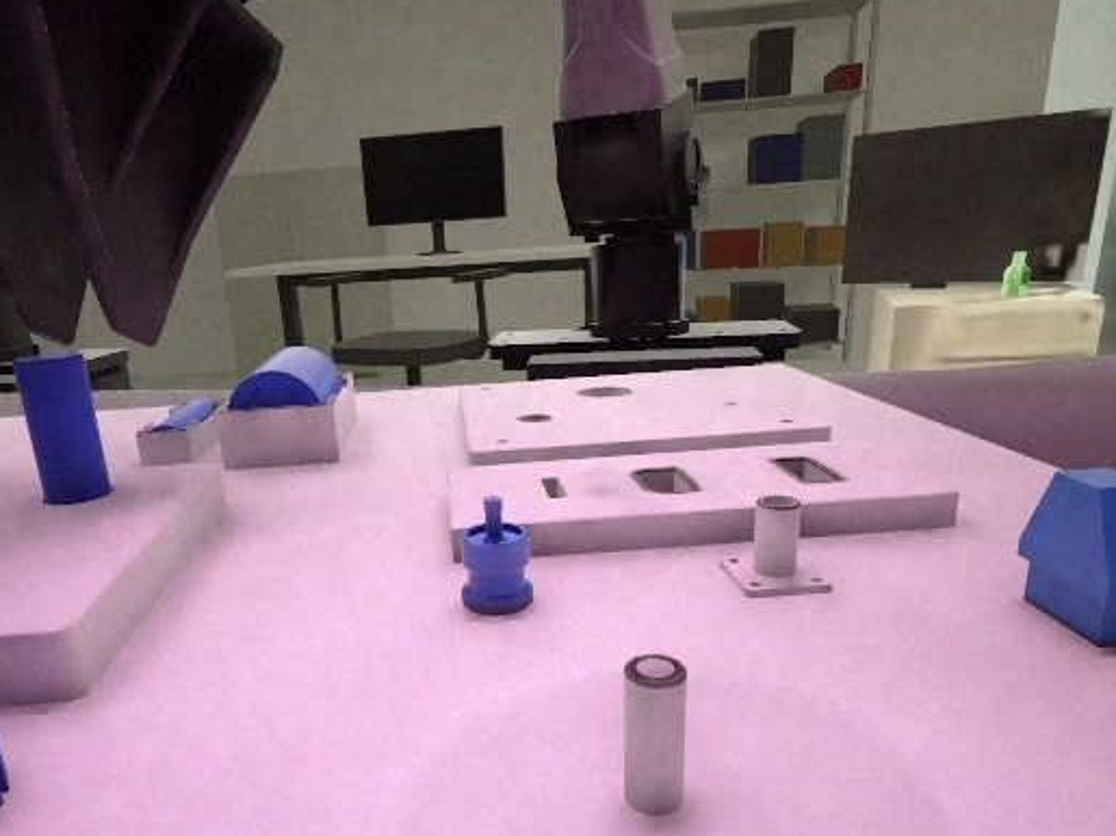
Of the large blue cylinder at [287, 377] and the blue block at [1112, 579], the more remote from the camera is the large blue cylinder.
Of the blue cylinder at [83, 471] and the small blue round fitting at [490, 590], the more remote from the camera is the blue cylinder.
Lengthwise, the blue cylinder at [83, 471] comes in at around 0.04 m.
